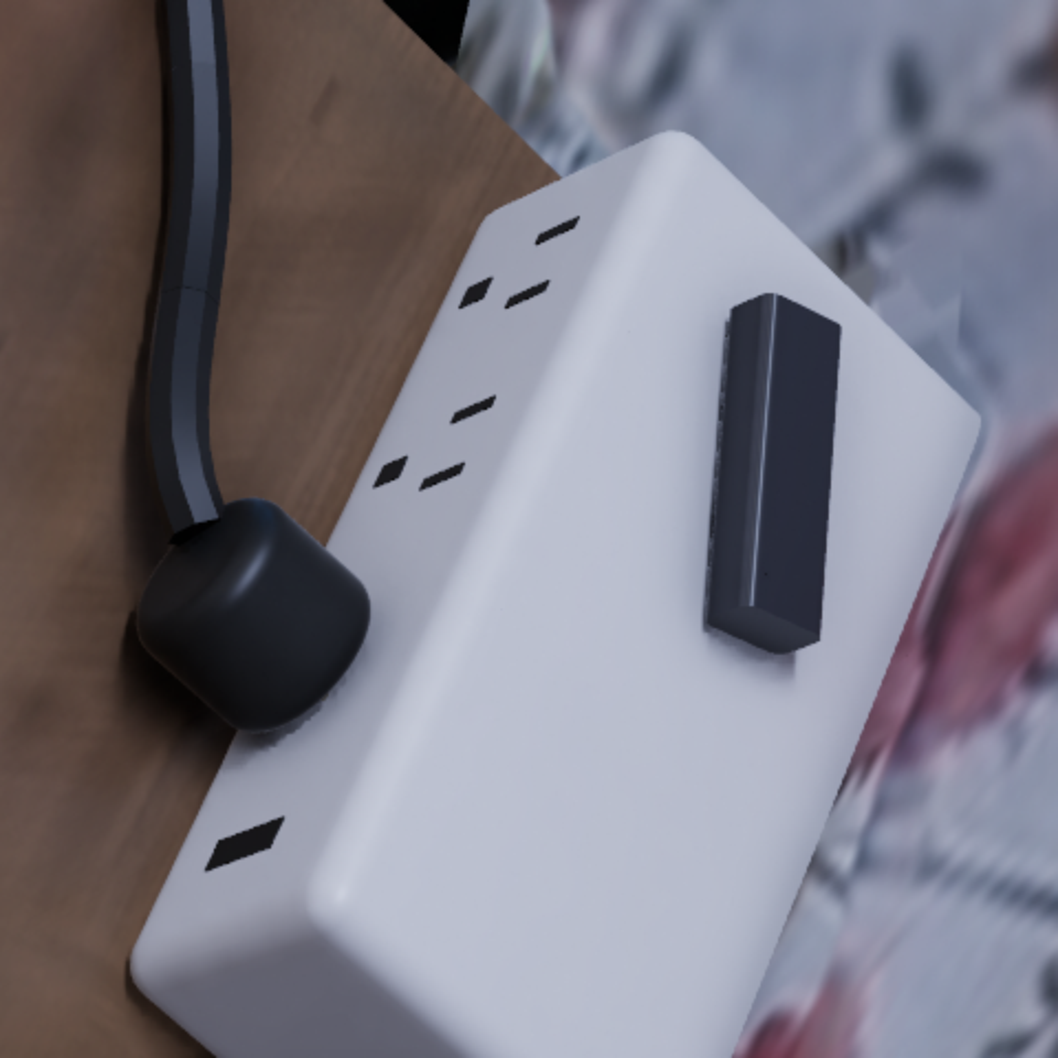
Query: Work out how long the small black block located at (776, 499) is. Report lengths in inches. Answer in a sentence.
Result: Taking its longest dimension, the small black block located at (776, 499) measures about 1.9 inches.
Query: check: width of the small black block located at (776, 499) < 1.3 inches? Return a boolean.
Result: true
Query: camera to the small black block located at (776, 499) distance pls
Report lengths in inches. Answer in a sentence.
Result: Looking through the camera, the small black block located at (776, 499) is about 31.7 inches away.
